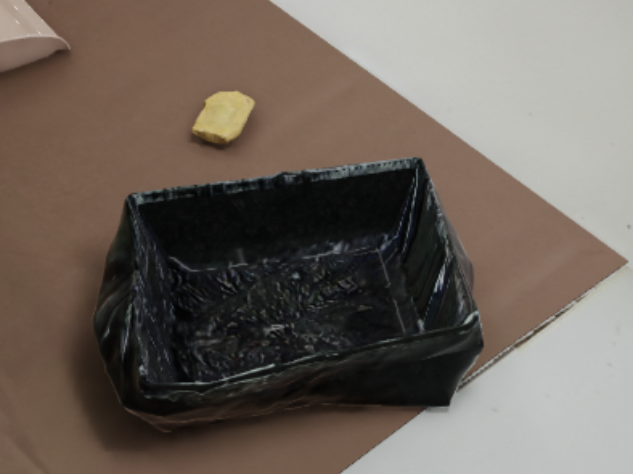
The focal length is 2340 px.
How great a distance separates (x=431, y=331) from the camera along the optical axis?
2272 mm

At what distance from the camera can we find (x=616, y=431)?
2323 millimetres

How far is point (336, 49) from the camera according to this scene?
2.703 meters

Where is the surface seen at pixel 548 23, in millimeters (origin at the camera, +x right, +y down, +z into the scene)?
(270, -249, 2733)

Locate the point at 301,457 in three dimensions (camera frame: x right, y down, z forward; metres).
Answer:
(-0.015, 0.216, 2.302)

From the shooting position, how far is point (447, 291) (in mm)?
2340

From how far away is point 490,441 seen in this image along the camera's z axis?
231.6 cm

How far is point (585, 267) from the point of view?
2.469 metres

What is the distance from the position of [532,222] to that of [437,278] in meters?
0.197

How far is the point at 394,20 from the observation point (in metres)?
2.739

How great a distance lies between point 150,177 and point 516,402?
0.496 m

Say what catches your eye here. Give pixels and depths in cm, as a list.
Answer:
- black bag lined bin [264,270]: 243.6 cm

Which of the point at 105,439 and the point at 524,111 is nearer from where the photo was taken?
the point at 105,439

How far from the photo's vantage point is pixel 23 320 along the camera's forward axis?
2.425 metres

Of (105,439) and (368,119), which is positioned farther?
(368,119)

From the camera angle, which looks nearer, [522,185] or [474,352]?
[474,352]

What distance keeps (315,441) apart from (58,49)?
0.637 m

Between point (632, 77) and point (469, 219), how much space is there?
0.294 m
